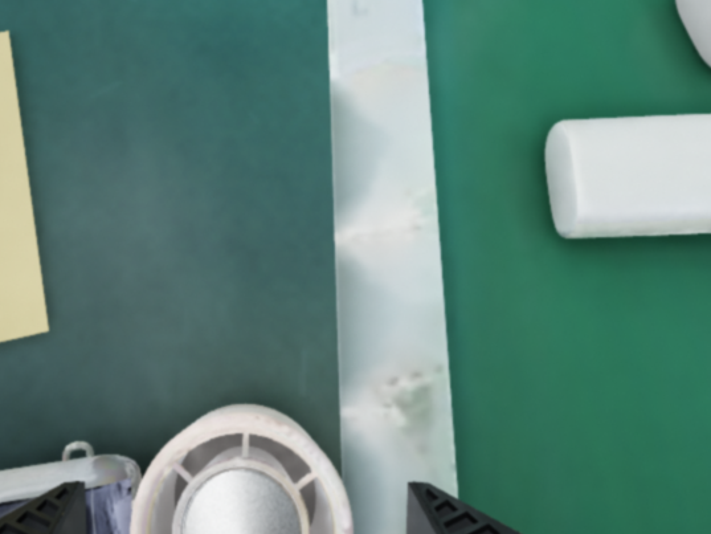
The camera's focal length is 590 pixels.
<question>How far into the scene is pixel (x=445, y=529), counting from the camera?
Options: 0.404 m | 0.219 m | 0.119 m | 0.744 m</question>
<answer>0.119 m</answer>
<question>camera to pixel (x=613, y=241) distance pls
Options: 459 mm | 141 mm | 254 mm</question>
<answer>254 mm</answer>
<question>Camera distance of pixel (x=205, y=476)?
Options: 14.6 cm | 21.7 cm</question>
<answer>14.6 cm</answer>
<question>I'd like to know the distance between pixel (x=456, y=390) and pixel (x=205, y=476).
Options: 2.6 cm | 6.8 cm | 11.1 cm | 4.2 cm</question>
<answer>11.1 cm</answer>
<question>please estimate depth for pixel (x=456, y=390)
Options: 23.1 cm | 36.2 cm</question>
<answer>23.1 cm</answer>
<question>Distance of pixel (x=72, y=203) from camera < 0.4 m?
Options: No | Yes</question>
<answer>Yes</answer>
